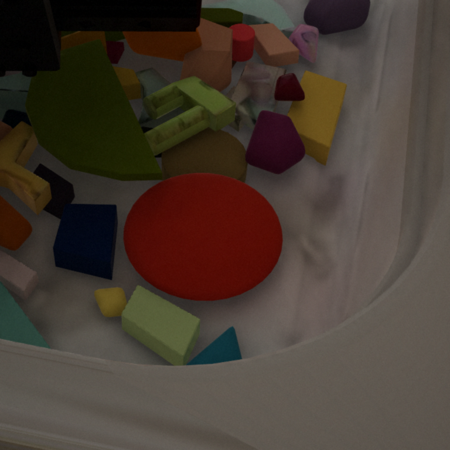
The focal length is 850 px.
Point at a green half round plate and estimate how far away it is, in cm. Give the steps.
Position in the image: (117, 148)
Edge pixels: (42, 147), (131, 106)
Size in the image = √((131 − 42)² + (147 − 106)²) = 98 px
Physical size ≈ 3.1 cm
Distance = focal length × physical size ÷ size in the image = 850 × 3.1 ÷ 98 = 26.9 cm
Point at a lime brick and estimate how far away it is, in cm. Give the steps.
Position in the image: (158, 329)
Edge pixels: (124, 307), (194, 346)
Size in the image = √((194 − 124)² + (346 − 307)²) = 80 px
Physical size ≈ 2.2 cm
Distance = focal length × physical size ÷ size in the image = 850 × 2.2 ÷ 80 = 23.4 cm
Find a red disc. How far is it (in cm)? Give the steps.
Position in the image: (186, 246)
Edge pixels: (123, 236), (282, 236)
Size in the image = 282 − 123 = 159 px
Physical size ≈ 4.7 cm
Distance = focal length × physical size ÷ size in the image = 850 × 4.7 ÷ 159 = 25.1 cm
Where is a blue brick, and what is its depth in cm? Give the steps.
Position in the image: (79, 234)
Edge pixels: (81, 272), (88, 203)
Size in the image = √((88 − 81)² + (272 − 203)²) = 69 px
Physical size ≈ 2.1 cm
Distance = focal length × physical size ÷ size in the image = 850 × 2.1 ÷ 69 = 25.9 cm
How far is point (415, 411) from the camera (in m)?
0.138
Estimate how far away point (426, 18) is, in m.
0.233
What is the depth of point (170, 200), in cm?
25.5
